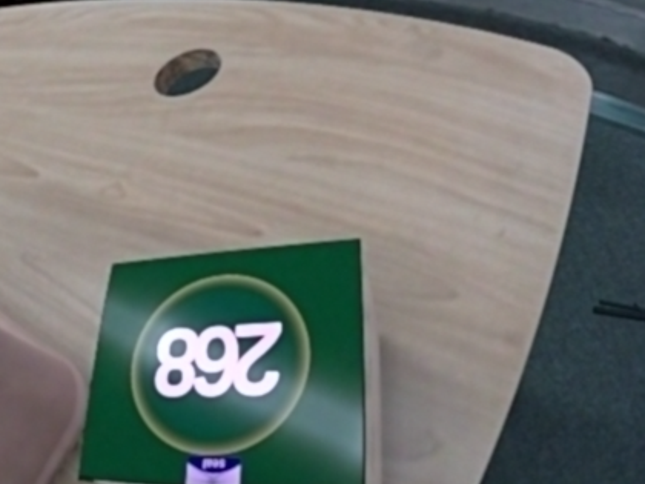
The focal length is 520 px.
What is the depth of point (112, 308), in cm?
16.4
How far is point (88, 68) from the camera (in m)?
0.364
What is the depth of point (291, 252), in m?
0.155
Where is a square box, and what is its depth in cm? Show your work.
Pixel: (195, 338)
Edges: (92, 371), (379, 371)
Size in the image = 379 - 92 = 287 px
True size ≈ 8.8 cm
Depth = focal length × true size / size in the image = 520 × 8.8 / 287 = 15.9 cm
